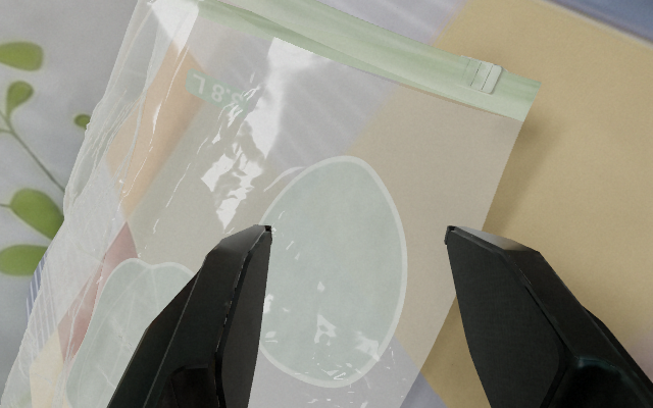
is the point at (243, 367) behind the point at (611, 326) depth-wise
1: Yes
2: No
2
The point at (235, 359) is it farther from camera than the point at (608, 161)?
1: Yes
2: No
2
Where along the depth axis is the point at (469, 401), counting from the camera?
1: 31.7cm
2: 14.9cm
2
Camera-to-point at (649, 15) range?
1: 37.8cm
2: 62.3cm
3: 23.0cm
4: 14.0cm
4
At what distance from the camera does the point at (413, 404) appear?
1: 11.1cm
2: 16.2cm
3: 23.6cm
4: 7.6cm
2
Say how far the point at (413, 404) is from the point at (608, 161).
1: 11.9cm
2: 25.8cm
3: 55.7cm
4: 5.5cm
1
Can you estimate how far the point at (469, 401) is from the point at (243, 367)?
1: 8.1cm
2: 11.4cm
2
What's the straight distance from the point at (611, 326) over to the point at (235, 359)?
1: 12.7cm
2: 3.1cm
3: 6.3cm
1
